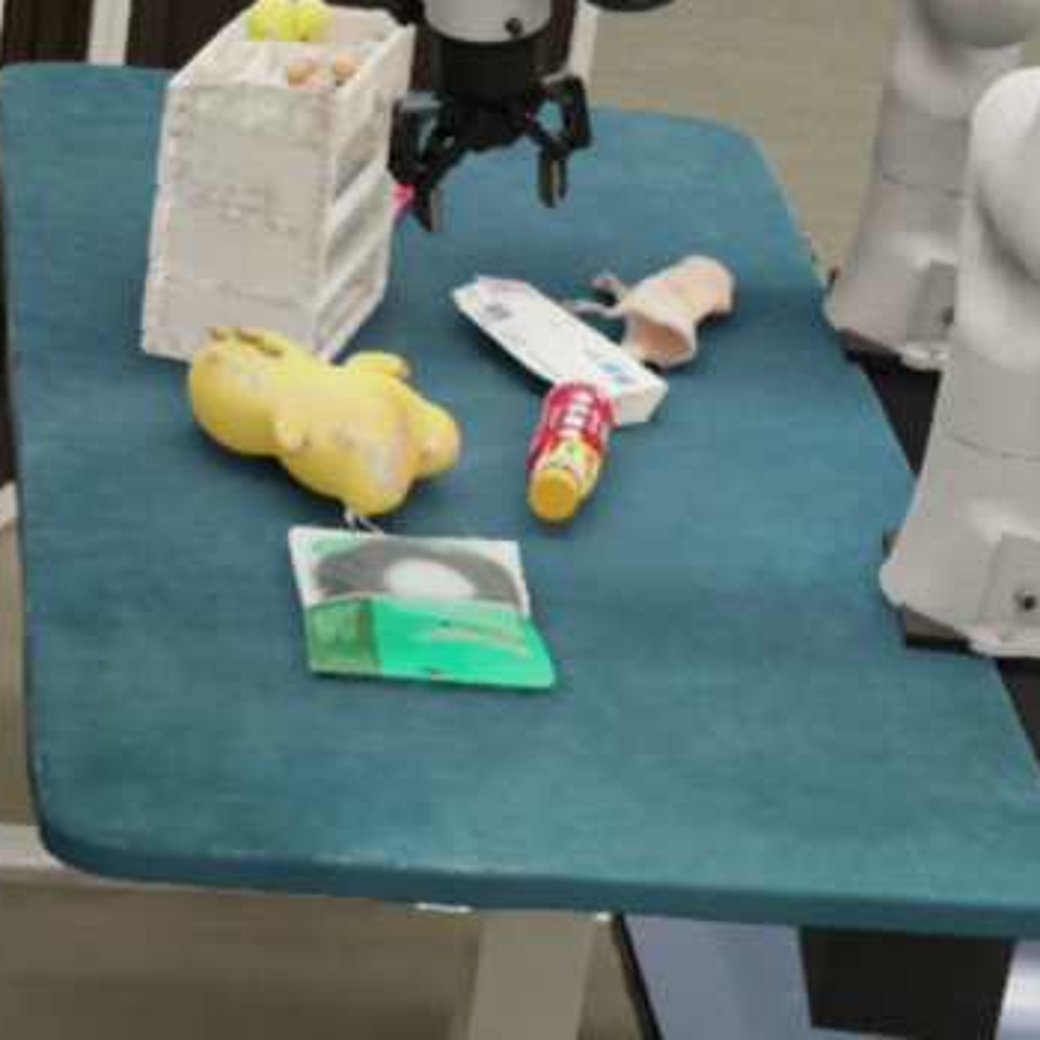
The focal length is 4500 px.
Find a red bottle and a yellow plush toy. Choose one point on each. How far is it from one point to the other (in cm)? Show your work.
Red bottle: pixel (569, 414), depth ≈ 341.1 cm
Yellow plush toy: pixel (352, 453), depth ≈ 329.1 cm
Difference across the image ≈ 16.3 cm
Depth difference = 341.1 - 329.1 = 12.0 cm
Distance = sqrt(difference across the image^2 + depth difference^2) = sqrt(16.3^2 + 12.0^2) = 20.2 cm
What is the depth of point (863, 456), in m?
3.546
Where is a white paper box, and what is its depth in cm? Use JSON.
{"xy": [545, 337], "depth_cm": 359.3}
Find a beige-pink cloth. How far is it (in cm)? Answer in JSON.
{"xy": [670, 292], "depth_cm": 370.1}
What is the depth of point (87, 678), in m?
3.044
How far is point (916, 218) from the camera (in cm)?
369.5
